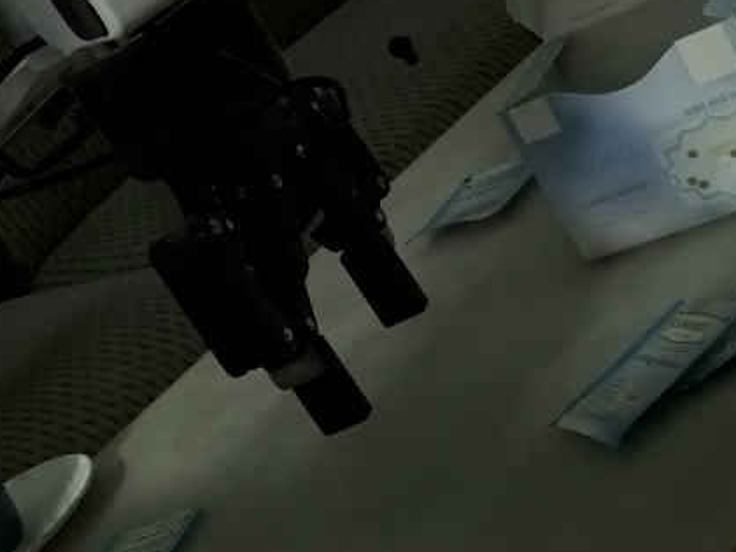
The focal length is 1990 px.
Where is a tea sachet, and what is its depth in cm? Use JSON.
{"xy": [603, 407], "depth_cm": 75.3}
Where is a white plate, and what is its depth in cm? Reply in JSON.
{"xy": [63, 482], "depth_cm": 106.6}
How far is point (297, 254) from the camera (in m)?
0.745
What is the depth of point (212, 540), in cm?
89.5
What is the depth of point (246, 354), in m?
0.726
